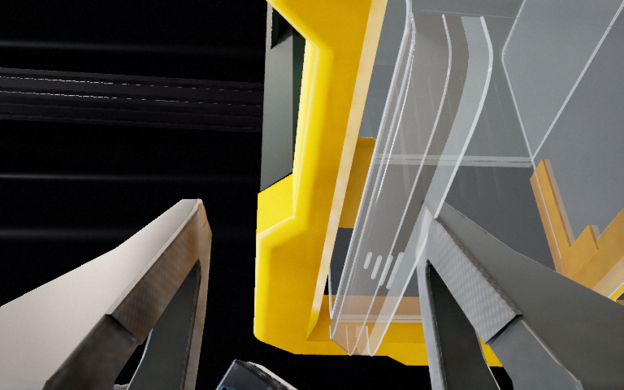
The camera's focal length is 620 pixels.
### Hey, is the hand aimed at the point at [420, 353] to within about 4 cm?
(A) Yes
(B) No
B

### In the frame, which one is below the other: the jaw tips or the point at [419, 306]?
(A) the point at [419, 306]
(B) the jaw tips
A

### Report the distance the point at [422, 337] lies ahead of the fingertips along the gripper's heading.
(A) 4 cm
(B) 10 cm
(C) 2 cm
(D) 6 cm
C

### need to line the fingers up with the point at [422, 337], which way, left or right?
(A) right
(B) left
A

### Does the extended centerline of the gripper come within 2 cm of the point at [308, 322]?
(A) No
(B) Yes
A

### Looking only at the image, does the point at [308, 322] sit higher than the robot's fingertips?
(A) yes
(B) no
B

